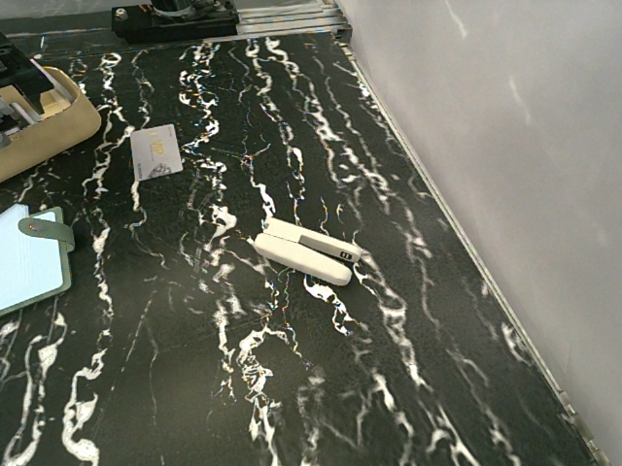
By what amount is the vip card at (160, 150) deeper than the green card holder at (6, 268)? Give it in cm. A rough figure will do. Answer: 9
Which one is closer up, point (495, 394) or point (77, 199)? Answer: point (495, 394)
Can you tell how far point (288, 176) is from the camera? Give it in cm. A rough figure will do. Answer: 34
I want the depth gap: how far behind point (172, 402) is point (51, 224)? Give it in cm. A rough figure will do. Answer: 4
